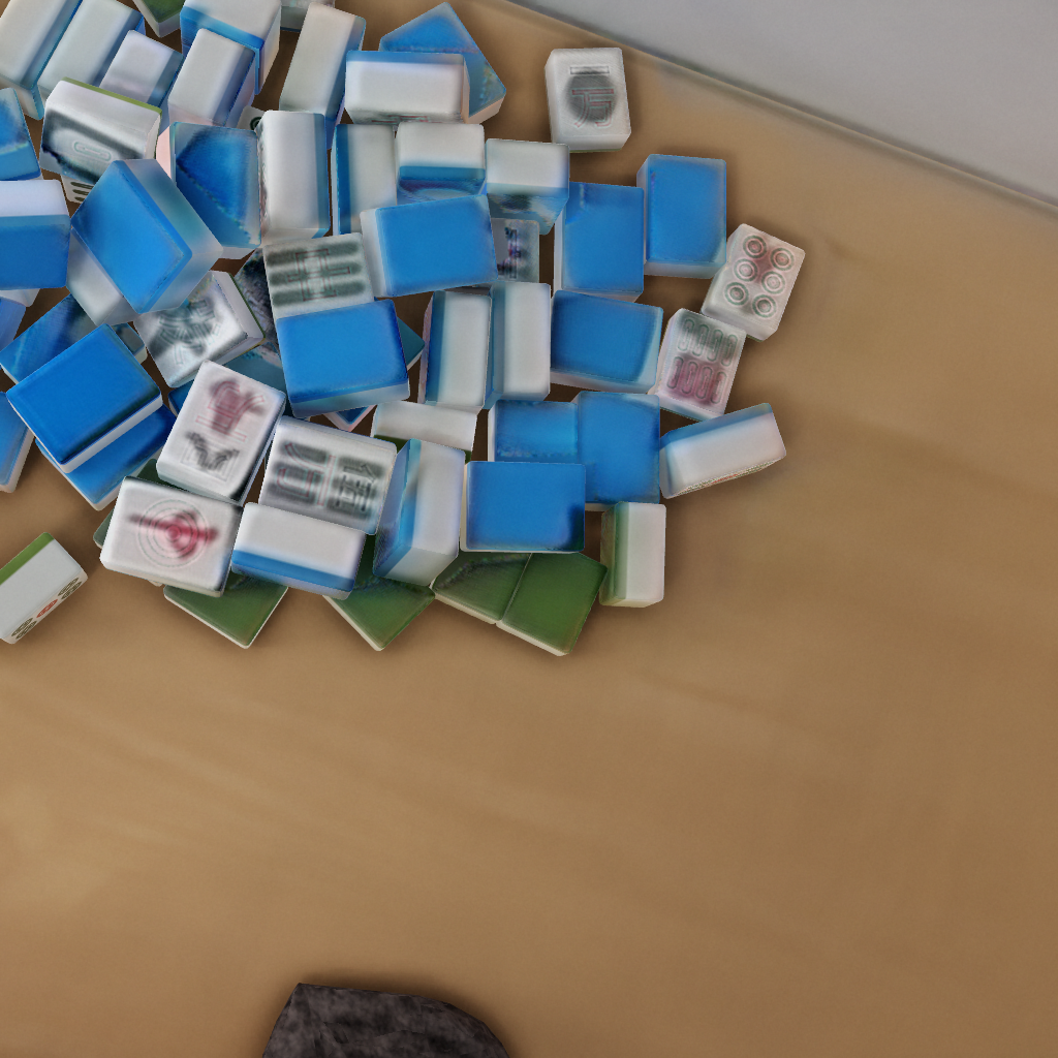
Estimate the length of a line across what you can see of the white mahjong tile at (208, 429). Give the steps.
Real size ≈ 3.2 cm
Edge pixels: (177, 416), (264, 454)
Apparent size = √((264 − 177)² + (454 − 416)²) = 95 px
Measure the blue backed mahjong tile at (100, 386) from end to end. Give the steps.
Real size ≈ 4.3 cm
Edge pixels: (34, 435), (137, 360)
Apparent size = √((137 − 34)² + (435 − 360)²) = 127 px
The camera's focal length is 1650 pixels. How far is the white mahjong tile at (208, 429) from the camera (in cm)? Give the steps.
Distance = focal length × real size / apparent size = 1650 × 3.2 / 95 = 55.6 cm
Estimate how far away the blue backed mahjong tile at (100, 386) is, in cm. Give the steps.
Distance = focal length × real size / apparent size = 1650 × 4.3 / 127 = 55.9 cm
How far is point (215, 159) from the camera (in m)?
0.584
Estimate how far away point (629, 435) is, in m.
0.621
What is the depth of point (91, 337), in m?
0.569
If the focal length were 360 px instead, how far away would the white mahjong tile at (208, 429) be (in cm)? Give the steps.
Distance = focal length × real size / apparent size = 360 × 3.2 / 95 = 12.1 cm
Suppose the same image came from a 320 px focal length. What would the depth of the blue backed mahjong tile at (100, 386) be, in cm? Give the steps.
Distance = focal length × real size / apparent size = 320 × 4.3 / 127 = 10.8 cm
